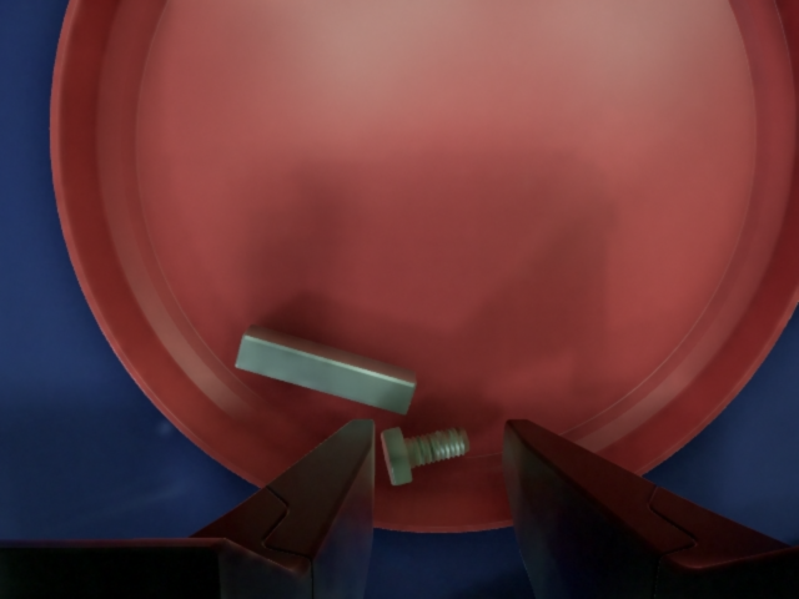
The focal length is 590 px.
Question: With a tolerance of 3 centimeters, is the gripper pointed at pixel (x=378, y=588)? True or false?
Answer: False.

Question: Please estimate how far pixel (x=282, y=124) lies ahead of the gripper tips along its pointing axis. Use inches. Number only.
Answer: 0.4

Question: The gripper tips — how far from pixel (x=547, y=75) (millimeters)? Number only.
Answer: 69

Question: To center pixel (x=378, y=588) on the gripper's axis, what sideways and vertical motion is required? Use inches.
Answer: 0.5 left / 1.6 down

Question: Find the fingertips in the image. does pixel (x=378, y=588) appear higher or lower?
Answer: Lower.

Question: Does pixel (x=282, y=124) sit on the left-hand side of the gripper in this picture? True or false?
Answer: True.

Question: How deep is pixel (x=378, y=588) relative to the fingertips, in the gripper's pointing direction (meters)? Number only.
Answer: 0.013

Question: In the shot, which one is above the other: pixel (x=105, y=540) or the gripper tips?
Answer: The gripper tips.

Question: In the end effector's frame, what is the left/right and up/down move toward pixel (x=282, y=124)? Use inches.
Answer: 1.1 left / 2.3 up

